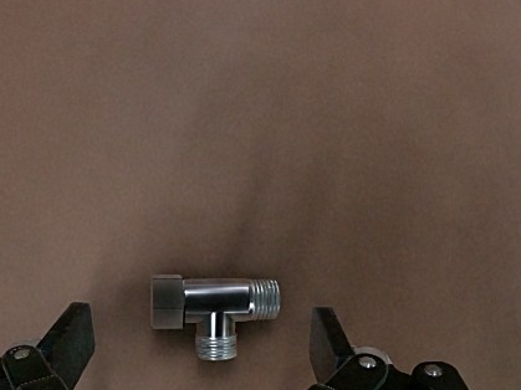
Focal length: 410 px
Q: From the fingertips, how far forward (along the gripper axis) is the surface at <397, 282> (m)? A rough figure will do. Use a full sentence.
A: The fingertips would draw even with the surface at <397, 282> after a forward move of 0.05m.
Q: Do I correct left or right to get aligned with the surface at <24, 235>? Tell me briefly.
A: The surface at <24, 235> is positioned to the gripper's left.
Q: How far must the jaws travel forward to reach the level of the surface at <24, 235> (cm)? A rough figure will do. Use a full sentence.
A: Along the gripper's pointing direction, the surface at <24, 235> lies ahead of the fingertips by 4cm.
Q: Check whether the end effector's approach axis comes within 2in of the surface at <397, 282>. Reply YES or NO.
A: NO
